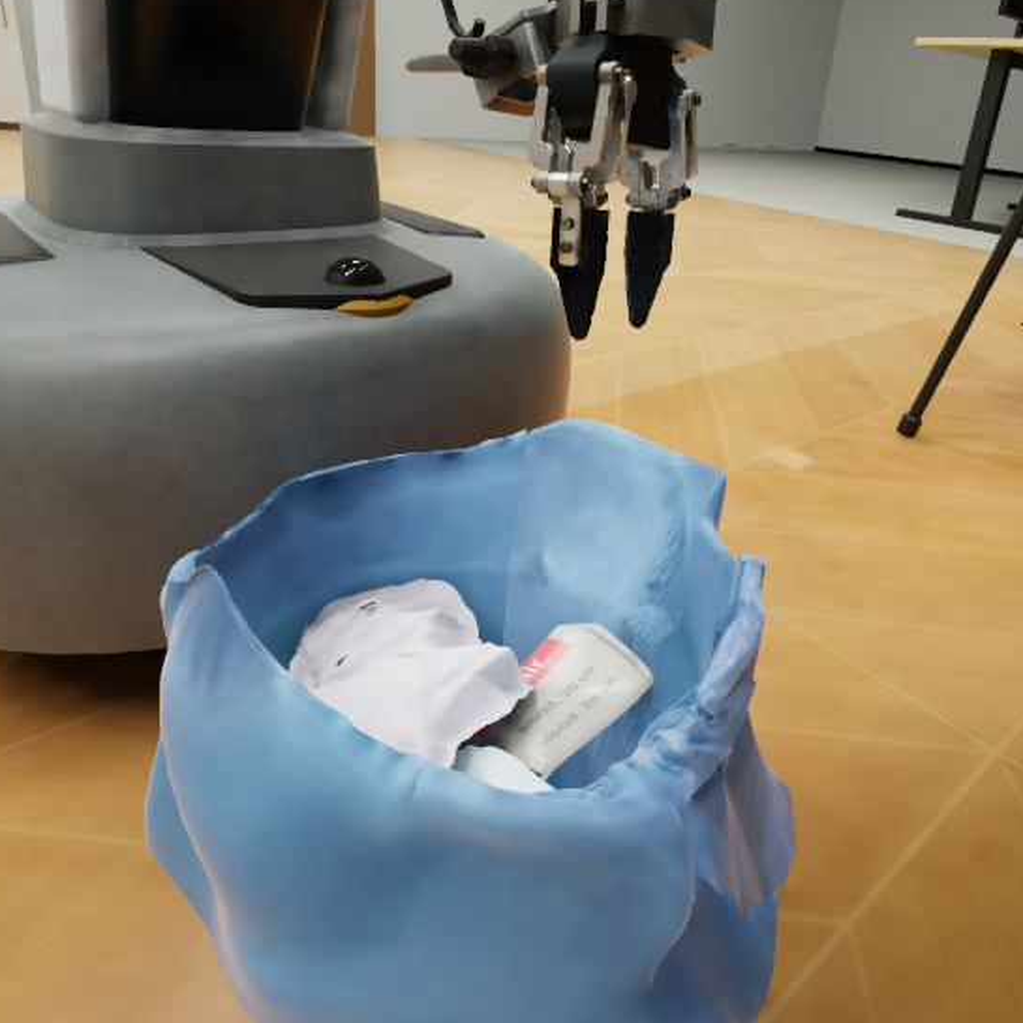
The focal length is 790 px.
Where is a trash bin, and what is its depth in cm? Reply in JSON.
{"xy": [453, 896], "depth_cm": 21.0}
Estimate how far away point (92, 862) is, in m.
0.422
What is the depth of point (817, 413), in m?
1.142
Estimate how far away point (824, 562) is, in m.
0.767
